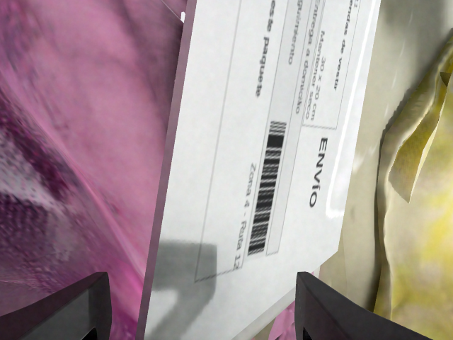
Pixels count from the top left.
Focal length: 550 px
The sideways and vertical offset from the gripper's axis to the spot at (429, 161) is 10.8 cm right and 2.3 cm down.
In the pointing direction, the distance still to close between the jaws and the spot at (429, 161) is 14.7 cm.
